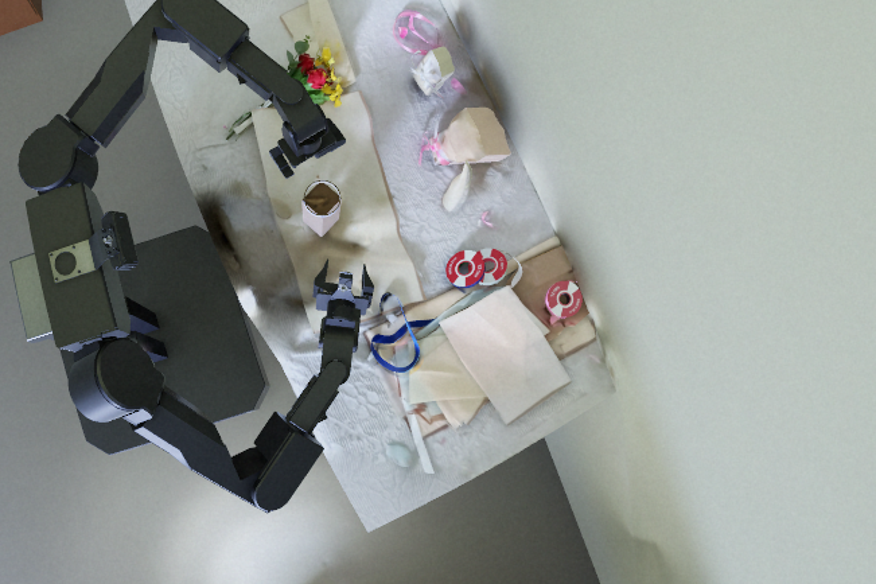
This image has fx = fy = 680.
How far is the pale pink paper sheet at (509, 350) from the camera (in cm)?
165.1
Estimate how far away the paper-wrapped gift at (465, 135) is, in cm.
170.5
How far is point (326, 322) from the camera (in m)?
1.285
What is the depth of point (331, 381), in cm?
122.8
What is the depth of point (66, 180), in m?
1.033
